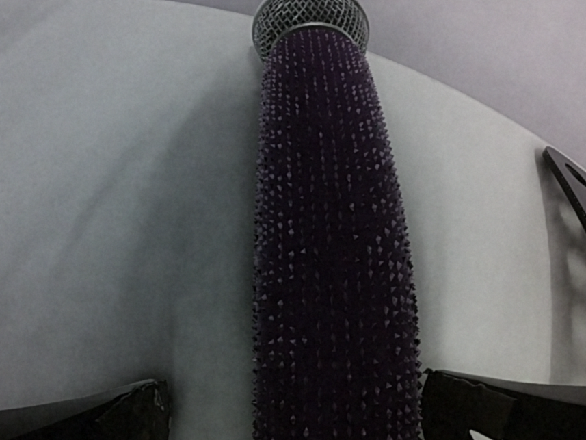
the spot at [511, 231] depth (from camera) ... 5 inches.
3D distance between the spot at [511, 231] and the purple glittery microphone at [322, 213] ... 5 inches.
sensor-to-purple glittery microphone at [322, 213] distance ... 3 inches.
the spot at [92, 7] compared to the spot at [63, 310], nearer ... The spot at [63, 310].
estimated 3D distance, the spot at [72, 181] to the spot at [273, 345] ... 4 inches.
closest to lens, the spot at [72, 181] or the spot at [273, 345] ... The spot at [273, 345].
